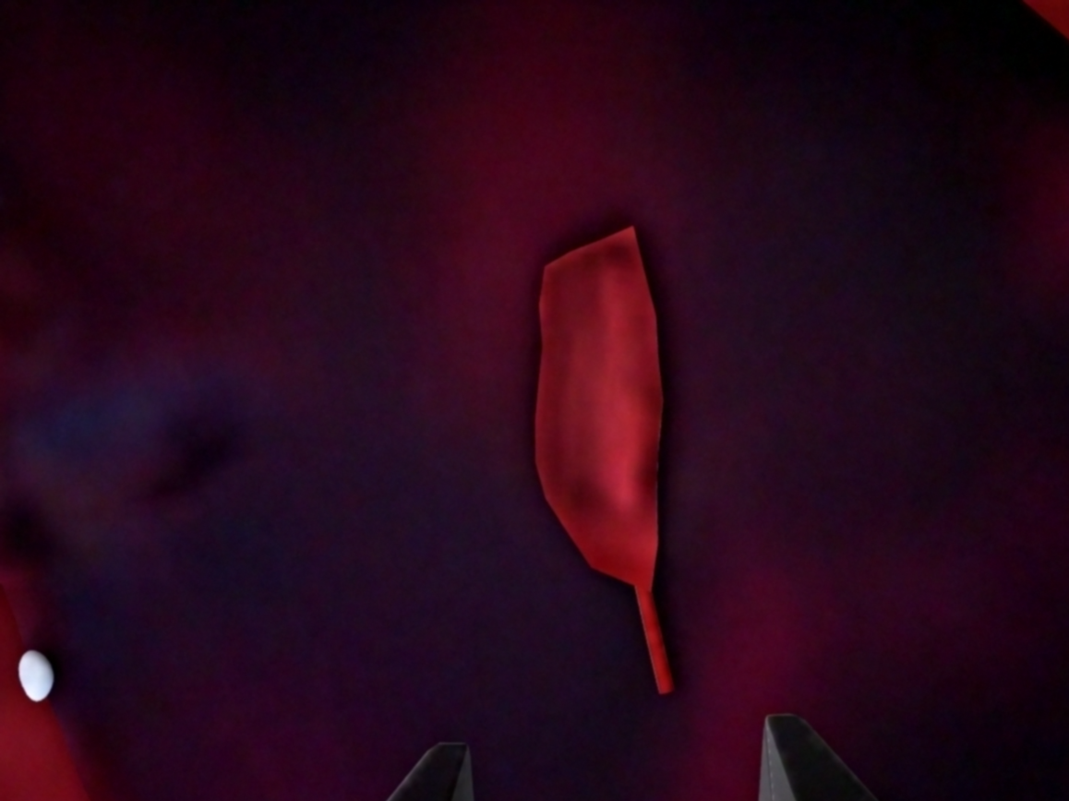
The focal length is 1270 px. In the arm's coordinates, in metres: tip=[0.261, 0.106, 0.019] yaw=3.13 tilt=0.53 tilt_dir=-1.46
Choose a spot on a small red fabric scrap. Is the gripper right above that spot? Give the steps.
Small red fabric scrap: at (618, 320)
Going straight down, the gripper lands at: (643, 679)
Gap right in the image ~ -0.003 m
Gap up in the image ~ 0.047 m
Image right, in the arm's axes = (cos(yaw), sin(yaw)) = (cos(3.13), sin(3.13)) = (-1.000, 0.012)
Image up, in the arm's axes = (-sin(yaw), cos(yaw)) = (-0.012, -1.000)
Move = gap right * image right + gap up * image up = -0.003 * (-1.000, 0.012) + 0.047 * (-0.012, -1.000) = (0.002, -0.047) m
New position = tip + move = (0.261, 0.106) + (0.002, -0.047) = (0.263, 0.059) m
Length of the move = sqrt(0.002**2 + (-0.047)**2) = 0.047 m
Lined up (within 0.02 m)? 0.047 >= 0.02, so no
